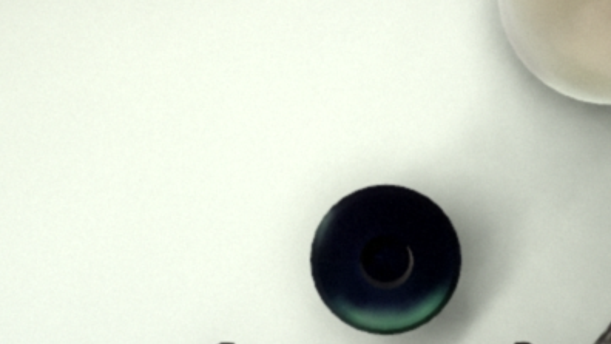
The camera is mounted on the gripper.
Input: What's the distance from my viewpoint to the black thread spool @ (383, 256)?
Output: Its depth is about 16.0 centimetres.
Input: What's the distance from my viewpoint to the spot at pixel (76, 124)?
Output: Its depth is about 19.4 centimetres.
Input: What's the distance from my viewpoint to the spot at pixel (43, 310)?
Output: Its depth is about 19.6 centimetres.
